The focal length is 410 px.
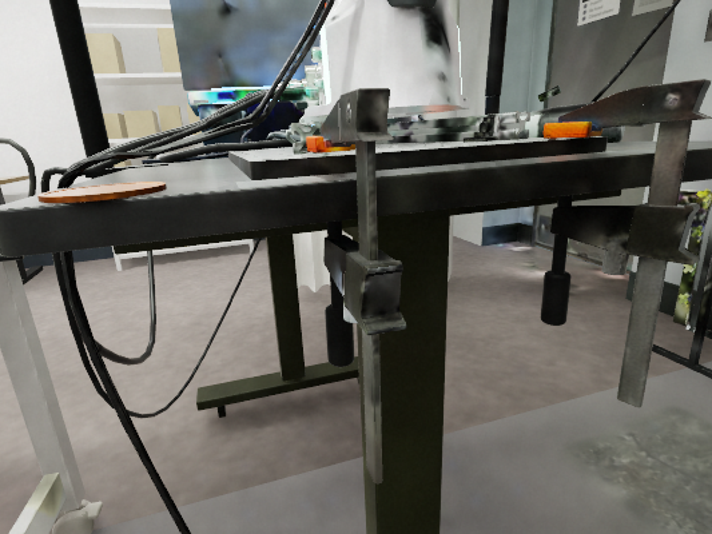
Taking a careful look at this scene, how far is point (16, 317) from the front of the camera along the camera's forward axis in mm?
780

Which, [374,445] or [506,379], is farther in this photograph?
[506,379]

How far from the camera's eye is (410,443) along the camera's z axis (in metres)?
0.442

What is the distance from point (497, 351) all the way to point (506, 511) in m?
0.790

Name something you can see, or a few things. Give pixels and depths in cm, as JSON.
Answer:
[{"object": "round orange coaster", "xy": [106, 194], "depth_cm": 20.9}]

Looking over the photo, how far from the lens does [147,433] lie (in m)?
1.306

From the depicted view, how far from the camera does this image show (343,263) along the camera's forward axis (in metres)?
0.272

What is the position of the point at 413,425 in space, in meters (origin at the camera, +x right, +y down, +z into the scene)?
(0.059, 0.165, 0.435)

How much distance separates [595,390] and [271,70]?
4.700 ft

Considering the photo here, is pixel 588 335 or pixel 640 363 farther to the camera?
pixel 588 335

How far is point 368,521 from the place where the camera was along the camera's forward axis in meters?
0.500

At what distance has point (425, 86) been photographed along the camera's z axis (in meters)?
0.385

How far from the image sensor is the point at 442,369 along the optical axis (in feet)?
1.398

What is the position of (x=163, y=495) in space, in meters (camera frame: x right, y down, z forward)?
(-0.200, 0.237, 0.420)

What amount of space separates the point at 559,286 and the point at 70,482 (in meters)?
1.086

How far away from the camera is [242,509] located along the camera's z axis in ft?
3.368

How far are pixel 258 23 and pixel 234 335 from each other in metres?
1.504

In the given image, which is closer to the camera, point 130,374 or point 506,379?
point 506,379
